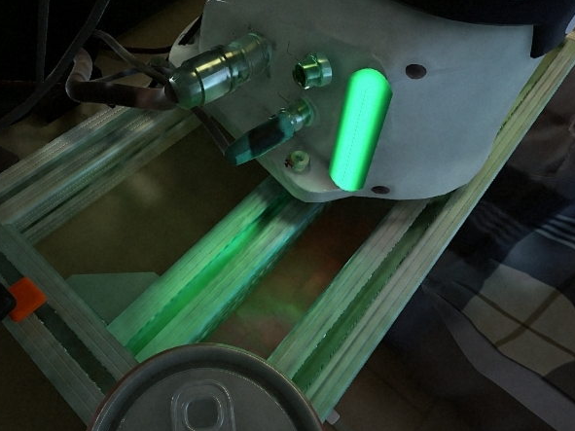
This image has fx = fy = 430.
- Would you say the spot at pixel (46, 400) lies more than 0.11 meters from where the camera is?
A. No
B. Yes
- B. Yes
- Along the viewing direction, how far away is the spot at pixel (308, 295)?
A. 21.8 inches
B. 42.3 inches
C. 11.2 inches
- C. 11.2 inches
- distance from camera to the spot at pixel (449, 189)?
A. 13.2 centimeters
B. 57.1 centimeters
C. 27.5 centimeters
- C. 27.5 centimeters
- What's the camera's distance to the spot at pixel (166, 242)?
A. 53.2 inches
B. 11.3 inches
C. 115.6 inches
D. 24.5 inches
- B. 11.3 inches
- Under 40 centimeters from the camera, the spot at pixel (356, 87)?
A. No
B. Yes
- B. Yes
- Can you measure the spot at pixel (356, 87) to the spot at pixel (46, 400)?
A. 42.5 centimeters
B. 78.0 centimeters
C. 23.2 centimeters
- C. 23.2 centimeters
